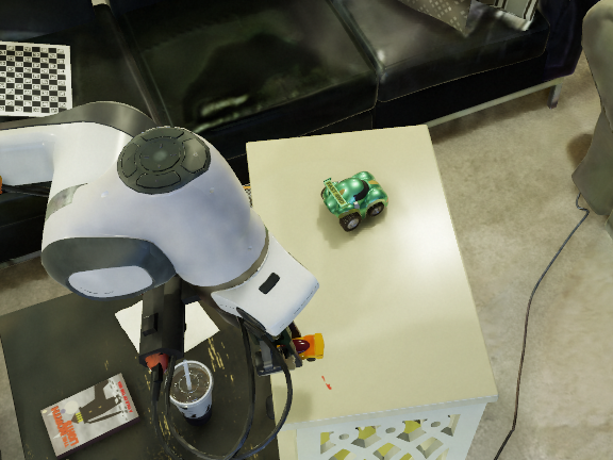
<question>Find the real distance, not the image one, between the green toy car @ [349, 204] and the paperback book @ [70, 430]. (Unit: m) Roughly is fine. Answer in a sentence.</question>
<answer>A string stretched from the green toy car @ [349, 204] to the paperback book @ [70, 430] would measure 0.9 m.</answer>
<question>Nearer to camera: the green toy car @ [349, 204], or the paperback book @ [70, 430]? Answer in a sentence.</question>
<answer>When the green toy car @ [349, 204] and the paperback book @ [70, 430] are compared by distance to the camera, the closer is the green toy car.</answer>
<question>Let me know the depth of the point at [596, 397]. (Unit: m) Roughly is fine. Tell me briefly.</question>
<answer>The point at [596, 397] is at a depth of 2.1 m.</answer>
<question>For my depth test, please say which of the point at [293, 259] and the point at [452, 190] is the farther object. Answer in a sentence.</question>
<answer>Of the point at [293, 259] and the point at [452, 190], the one sitting further away is the point at [452, 190].</answer>
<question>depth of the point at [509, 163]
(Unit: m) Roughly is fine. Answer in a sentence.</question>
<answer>The point at [509, 163] has a depth from the camera of 2.6 m.</answer>
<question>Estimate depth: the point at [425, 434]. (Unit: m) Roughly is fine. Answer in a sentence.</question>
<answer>The distance between the lens and the point at [425, 434] is 1.1 m.</answer>
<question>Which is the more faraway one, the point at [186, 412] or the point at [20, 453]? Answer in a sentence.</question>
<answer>Looking at the point at [186, 412] and the point at [20, 453], the one further back is the point at [20, 453].</answer>
